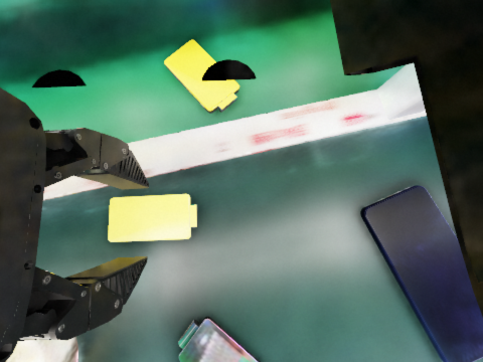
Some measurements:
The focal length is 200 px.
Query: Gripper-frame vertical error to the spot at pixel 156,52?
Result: In the gripper's own frame, the vertical correction needed to align with the spot at pixel 156,52 is 0.223 m up.
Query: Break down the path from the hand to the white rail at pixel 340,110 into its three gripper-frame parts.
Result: The displacement from the fingertips to the white rail in the end-effector frame is 0.223 m right, 0.129 m up and 0.031 m forward.
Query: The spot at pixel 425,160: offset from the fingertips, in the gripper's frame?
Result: Measured from the fingertips in the tool frame, the spot at pixel 425,160 lies 0.314 m right, 0.068 m up and 0.039 m forward.
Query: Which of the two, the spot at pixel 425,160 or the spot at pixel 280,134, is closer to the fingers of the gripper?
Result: Between the spot at pixel 425,160 and the spot at pixel 280,134, the closer to the fingers is the spot at pixel 280,134.
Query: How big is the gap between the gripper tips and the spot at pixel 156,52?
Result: Straight-line range from the fingertips to the spot at pixel 156,52: 0.226 m.
